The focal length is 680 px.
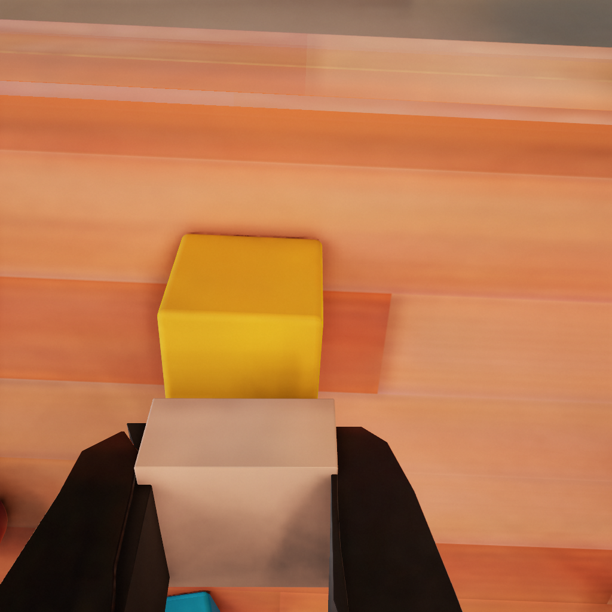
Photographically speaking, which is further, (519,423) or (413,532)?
(519,423)

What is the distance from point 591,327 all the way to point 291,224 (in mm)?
74

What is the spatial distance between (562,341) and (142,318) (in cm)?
9.8

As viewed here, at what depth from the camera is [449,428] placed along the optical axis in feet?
0.577

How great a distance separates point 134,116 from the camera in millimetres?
128

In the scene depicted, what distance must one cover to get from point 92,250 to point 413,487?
108 mm

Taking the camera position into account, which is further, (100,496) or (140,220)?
(140,220)

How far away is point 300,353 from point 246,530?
34 mm

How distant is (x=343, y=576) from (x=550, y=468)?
120 mm

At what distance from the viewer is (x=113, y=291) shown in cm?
15.2

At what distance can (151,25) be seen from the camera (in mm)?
209

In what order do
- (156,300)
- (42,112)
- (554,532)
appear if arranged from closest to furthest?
(42,112), (156,300), (554,532)

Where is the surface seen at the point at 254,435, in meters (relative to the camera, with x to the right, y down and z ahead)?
(-0.008, 0.019, 0.100)

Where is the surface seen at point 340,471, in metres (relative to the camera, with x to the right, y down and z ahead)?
(0.005, 0.024, 0.097)

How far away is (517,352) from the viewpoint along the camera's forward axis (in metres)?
0.161

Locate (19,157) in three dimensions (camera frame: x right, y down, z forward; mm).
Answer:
(-57, -29, 134)

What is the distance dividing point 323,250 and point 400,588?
79mm

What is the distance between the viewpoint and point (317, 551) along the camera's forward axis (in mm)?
106

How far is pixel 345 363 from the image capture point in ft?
0.536

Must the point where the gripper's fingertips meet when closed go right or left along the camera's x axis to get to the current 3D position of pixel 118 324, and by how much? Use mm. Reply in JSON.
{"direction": "left", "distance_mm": 34}

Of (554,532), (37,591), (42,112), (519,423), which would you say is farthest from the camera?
(554,532)

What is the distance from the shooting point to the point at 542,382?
0.166m

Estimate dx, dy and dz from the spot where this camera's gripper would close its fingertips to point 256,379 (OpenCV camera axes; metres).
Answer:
(0.001, -0.014, 0.013)

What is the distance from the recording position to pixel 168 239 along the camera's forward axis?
0.472 feet

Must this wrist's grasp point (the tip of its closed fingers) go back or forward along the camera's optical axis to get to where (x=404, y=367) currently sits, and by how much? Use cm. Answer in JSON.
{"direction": "forward", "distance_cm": 5.0}

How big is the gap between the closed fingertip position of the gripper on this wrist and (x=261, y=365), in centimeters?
2.0

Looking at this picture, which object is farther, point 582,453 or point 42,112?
point 582,453
